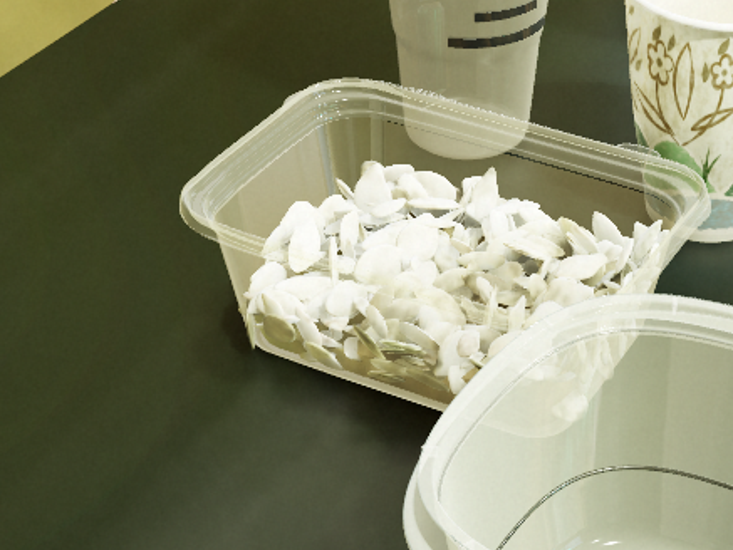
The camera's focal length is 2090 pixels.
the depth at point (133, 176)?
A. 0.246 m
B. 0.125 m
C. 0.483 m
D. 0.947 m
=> D
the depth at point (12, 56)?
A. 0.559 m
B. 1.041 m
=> B
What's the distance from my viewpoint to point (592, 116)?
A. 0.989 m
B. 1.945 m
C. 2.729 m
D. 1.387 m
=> A
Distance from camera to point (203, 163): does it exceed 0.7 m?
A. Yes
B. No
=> A
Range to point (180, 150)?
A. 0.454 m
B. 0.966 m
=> B
